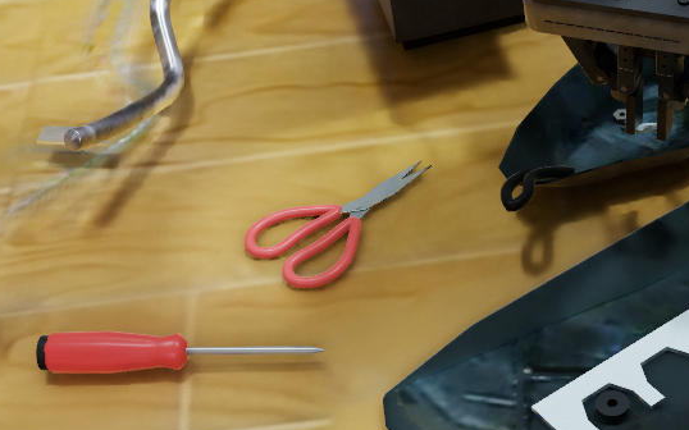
* **deeper object, the white slotted plastic strip seen at (573, 397) vs the bent metal bar seen at (144, 111):** The bent metal bar.
* **camera range to the red handled screwdriver seen at (132, 350):** 1116 mm.
* **Euclidean distance the white slotted plastic strip seen at (573, 397) to the black mat seen at (544, 329):** 70 mm.
* **the surface at (439, 17) range from camera:** 1360 mm.
* **range to the surface at (122, 365):** 1119 mm.
* **the black mat seen at (544, 329) depth estimate:** 1089 mm.
* **viewer distance to the surface at (521, 141):** 1215 mm.
* **the red handled scissors seen at (331, 215) z-depth:** 1220 mm.
